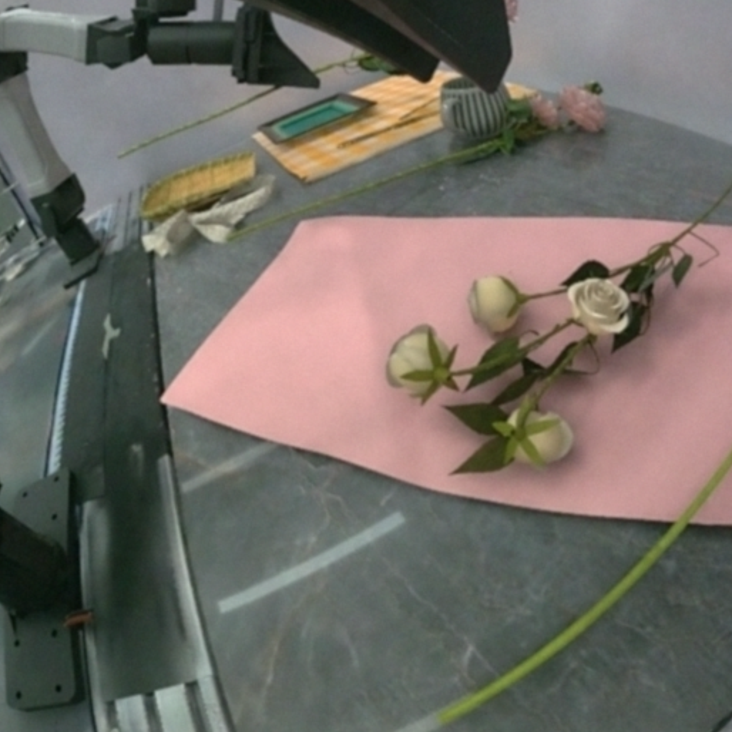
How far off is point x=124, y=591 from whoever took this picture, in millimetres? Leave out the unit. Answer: 241
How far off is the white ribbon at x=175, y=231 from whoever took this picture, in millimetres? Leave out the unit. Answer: 560
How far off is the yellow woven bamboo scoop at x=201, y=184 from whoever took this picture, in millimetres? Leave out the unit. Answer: 720
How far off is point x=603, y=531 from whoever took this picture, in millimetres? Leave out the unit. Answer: 204
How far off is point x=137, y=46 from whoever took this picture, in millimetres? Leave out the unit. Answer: 382
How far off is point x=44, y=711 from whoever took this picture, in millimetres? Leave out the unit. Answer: 178
